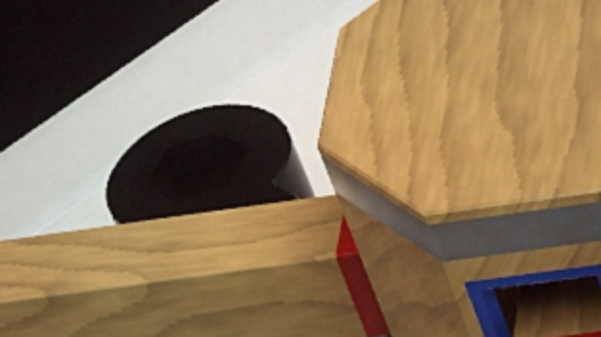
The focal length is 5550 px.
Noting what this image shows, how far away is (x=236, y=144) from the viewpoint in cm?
65.2

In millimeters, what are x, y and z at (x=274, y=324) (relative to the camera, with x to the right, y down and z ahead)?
(-3, 16, 573)

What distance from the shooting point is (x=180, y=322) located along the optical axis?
57.4 centimetres

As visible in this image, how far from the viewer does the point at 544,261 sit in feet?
1.769

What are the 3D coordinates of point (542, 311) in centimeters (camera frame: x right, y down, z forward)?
(2.4, 1.4, 54.9)

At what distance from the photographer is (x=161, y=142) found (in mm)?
656

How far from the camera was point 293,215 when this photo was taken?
0.572 m

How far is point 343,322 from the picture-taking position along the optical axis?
57.1cm

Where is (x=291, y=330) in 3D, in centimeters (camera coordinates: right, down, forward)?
(-0.1, 1.7, 57.3)

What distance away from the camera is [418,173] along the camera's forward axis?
54.2 centimetres

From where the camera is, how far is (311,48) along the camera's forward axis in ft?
2.741

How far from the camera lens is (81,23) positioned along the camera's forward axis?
0.862m
